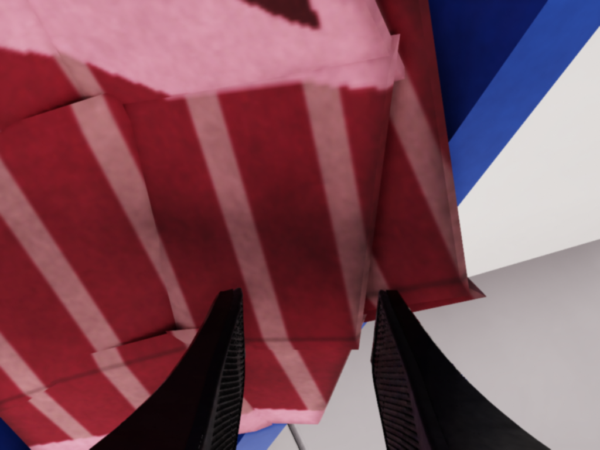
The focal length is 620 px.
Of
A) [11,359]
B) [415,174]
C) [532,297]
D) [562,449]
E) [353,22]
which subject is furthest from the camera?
[532,297]

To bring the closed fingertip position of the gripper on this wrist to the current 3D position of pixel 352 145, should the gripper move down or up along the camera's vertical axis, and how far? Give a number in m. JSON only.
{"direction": "up", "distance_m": 0.041}

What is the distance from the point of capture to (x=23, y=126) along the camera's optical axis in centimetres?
13.4

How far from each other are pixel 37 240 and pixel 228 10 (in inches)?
2.97

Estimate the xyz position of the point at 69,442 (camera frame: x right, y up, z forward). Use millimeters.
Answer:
(-77, -72, 205)

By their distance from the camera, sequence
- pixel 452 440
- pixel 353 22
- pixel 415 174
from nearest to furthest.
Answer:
pixel 452 440 < pixel 353 22 < pixel 415 174

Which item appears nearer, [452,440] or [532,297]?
[452,440]

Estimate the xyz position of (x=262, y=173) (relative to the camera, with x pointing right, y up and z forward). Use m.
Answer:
(-0.009, 0.012, 0.139)

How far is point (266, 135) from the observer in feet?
0.439

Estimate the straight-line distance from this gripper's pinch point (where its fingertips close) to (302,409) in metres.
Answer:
0.074

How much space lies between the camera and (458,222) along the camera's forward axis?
138 millimetres

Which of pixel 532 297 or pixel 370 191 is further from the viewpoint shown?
pixel 532 297

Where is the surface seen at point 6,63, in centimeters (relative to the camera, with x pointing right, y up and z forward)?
(-5.8, 3.2, 12.3)

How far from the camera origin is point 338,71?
0.123m

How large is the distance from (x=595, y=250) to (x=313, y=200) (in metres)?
0.528

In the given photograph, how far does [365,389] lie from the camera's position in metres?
0.414

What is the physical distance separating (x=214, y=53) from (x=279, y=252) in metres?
0.052

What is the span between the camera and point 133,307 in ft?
0.553

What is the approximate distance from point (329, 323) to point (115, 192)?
2.49 inches

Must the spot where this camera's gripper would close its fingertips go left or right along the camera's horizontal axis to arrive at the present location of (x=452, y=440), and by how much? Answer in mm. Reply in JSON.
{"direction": "right", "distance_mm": 20}

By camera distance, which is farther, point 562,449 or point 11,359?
point 562,449

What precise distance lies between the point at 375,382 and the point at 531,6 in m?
0.087

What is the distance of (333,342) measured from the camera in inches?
6.55

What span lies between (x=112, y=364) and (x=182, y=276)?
38 mm

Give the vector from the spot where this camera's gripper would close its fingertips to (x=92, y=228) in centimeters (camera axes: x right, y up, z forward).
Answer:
(-5.3, 2.3, 0.4)

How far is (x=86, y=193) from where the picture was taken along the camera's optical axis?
14.5 cm

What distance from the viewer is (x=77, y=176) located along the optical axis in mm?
142
